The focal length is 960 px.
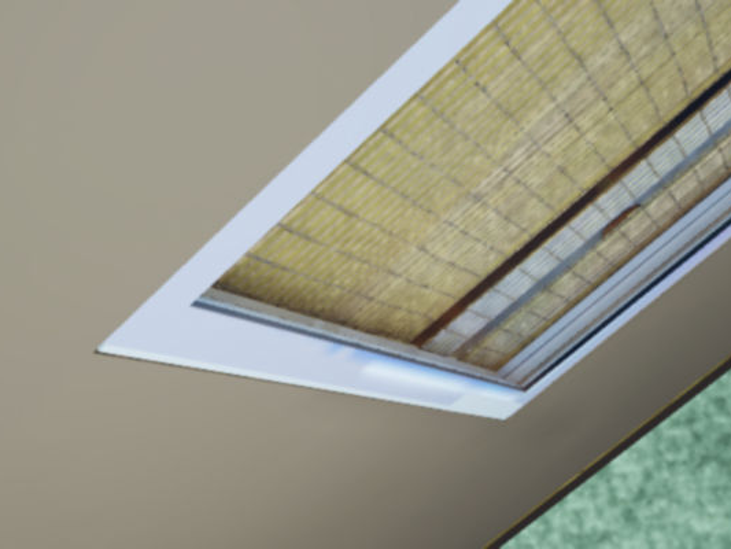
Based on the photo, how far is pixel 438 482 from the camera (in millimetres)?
1865

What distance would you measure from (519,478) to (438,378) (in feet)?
3.208

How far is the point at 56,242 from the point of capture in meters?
0.691

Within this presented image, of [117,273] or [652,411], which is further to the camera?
[652,411]

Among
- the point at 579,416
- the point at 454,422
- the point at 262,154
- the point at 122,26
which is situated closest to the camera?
the point at 122,26

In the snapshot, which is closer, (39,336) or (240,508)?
(39,336)

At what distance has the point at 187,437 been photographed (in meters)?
1.069

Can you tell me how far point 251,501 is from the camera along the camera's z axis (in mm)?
1353

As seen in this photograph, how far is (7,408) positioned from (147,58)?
14.75 inches

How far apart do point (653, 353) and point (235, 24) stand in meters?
1.605

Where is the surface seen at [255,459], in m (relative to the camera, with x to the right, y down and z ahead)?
(-0.141, 0.237, 1.235)

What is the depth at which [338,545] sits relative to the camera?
1.816 metres

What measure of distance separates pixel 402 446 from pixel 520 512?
48.15 inches

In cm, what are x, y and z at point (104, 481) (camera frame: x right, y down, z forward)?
(-28.2, 22.3, 104.0)

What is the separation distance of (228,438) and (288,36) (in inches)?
23.88

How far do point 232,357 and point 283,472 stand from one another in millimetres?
398

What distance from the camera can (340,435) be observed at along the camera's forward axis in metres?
1.345

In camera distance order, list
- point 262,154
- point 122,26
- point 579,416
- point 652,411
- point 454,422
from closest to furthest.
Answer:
point 122,26
point 262,154
point 454,422
point 579,416
point 652,411

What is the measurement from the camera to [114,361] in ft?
2.823

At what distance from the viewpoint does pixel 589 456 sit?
2.560m

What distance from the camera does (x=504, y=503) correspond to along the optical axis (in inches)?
94.76

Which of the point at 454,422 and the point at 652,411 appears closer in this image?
the point at 454,422

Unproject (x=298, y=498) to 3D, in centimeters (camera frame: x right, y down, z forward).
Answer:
(-10.2, 34.1, 146.1)
